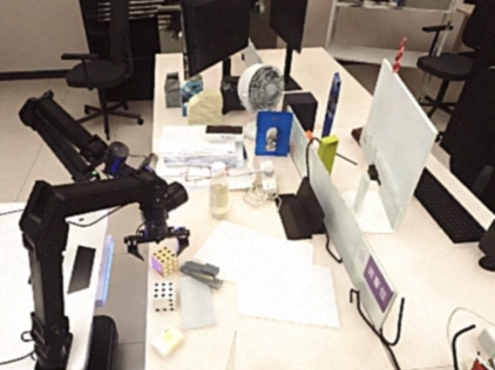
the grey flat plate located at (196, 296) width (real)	8 centimetres
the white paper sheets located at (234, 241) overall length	29 centimetres
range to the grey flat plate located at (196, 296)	107 centimetres
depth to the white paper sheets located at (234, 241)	124 centimetres
